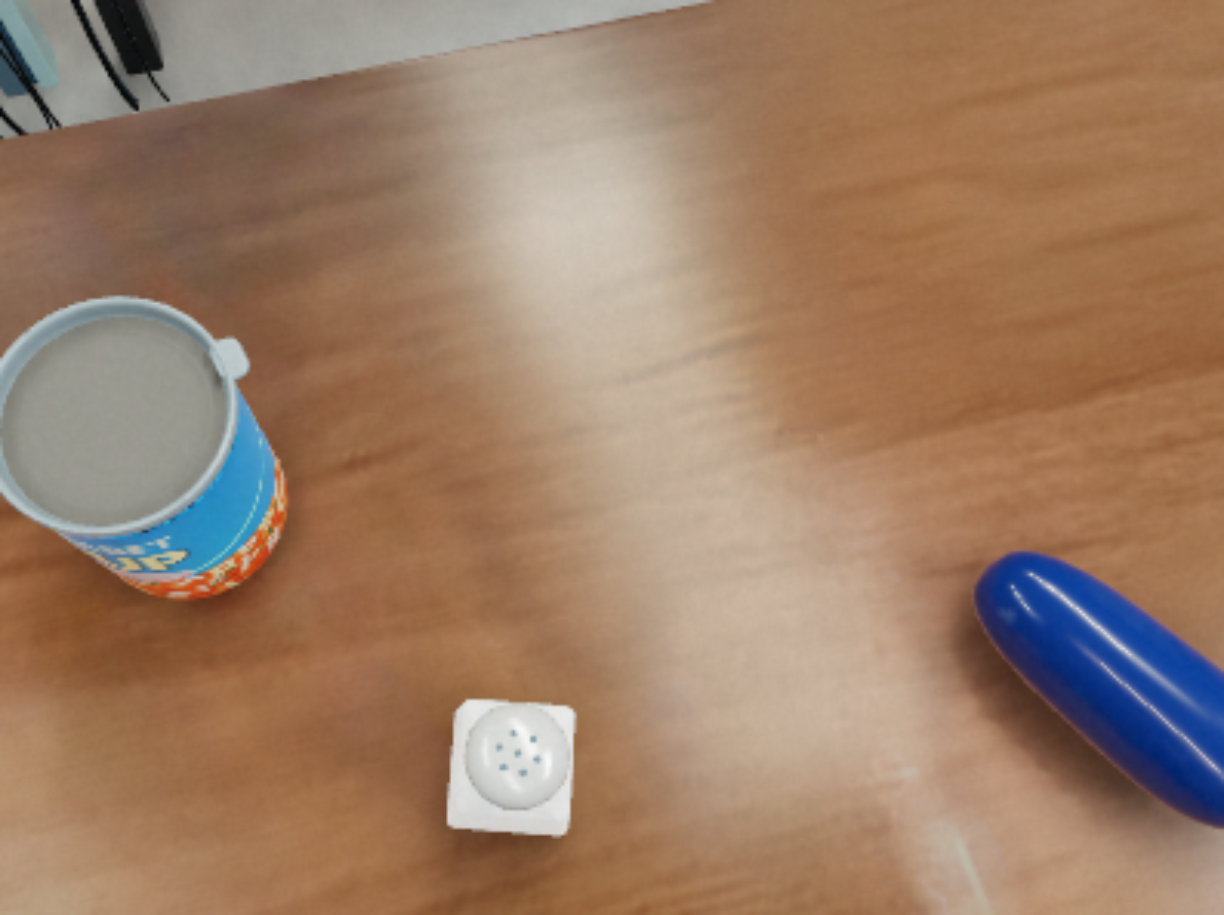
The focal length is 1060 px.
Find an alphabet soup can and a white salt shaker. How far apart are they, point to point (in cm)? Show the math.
Alphabet soup can: at (254, 494), depth ~ 31.3 cm
White salt shaker: at (525, 793), depth ~ 26.1 cm
Gap across the image ~ 10.9 cm
Depth gap = 31.3 - 26.1 = 5.2 cm
Distance = sqrt(gap across the image**2 + depth gap**2) = sqrt(10.9**2 + 5.2**2) = 12.1 cm
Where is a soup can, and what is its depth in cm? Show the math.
Location: (118, 460)
Edges: (52, 529), (164, 305)
Size in the image = sqrt((164 - 52)**2 + (529 - 305)**2) = 250 px
Actual size ~ 6.7 cm
Distance = focal length * actual size / size in the image = 1060 * 6.7 / 250 = 28.4 cm
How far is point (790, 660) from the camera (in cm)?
34.4
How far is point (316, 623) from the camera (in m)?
0.347
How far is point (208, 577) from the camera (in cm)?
32.9
